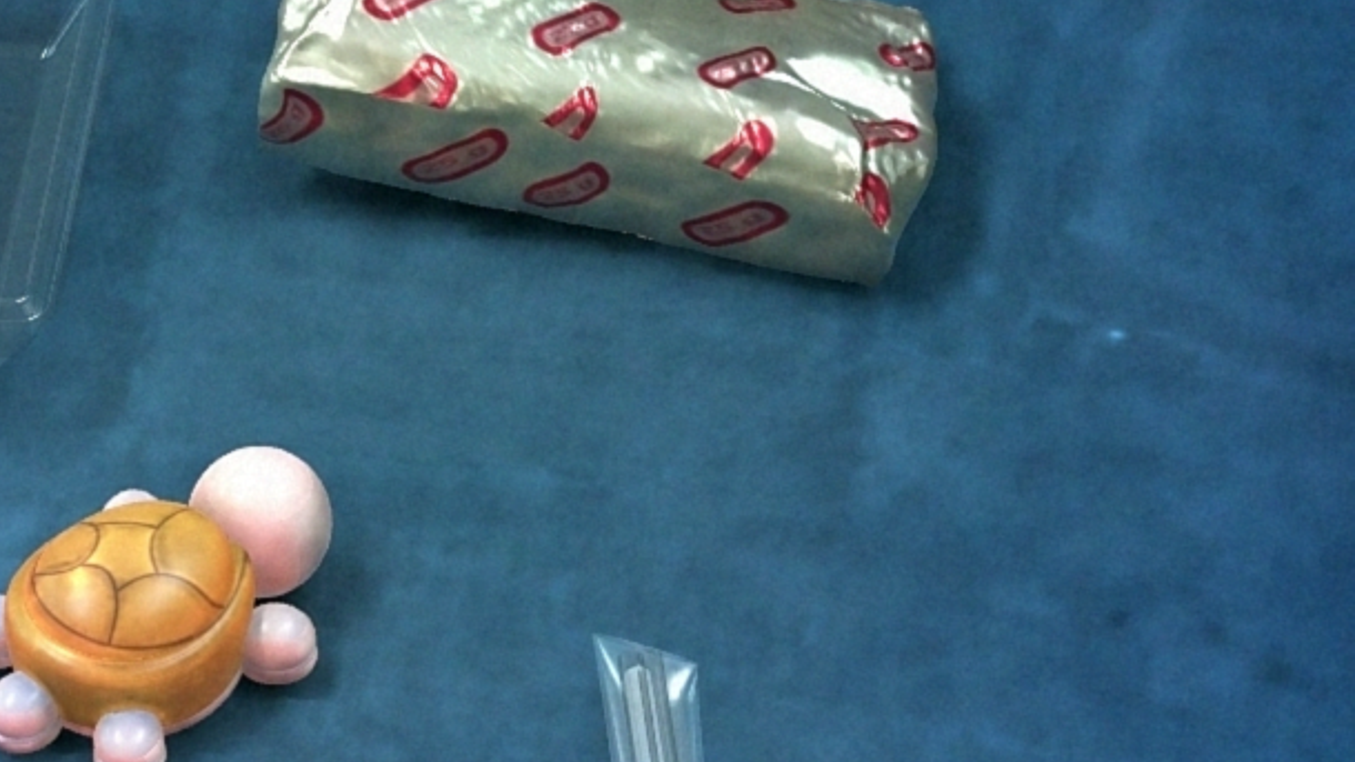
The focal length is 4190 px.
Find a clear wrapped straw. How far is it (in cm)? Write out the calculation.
Position in the image: (665, 745)
Edges: (606, 721), (699, 713)
Span in pixels = √((699 - 606)² + (721 - 713)²) = 93 px
Real span ≈ 1.8 cm
Distance = focal length · real span / span in pixels = 4190 · 1.8 / 93 = 81.1 cm
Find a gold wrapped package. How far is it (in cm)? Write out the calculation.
Position in the image: (378, 45)
Edges: (280, 6), (934, 166)
Span in pixels = √((934 - 280)² + (166 - 6)²) = 673 px
Real span ≈ 14.9 cm
Distance = focal length · real span / span in pixels = 4190 · 14.9 / 673 = 92.8 cm
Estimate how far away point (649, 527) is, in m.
0.877
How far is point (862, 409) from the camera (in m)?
0.906
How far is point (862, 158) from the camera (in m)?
0.917
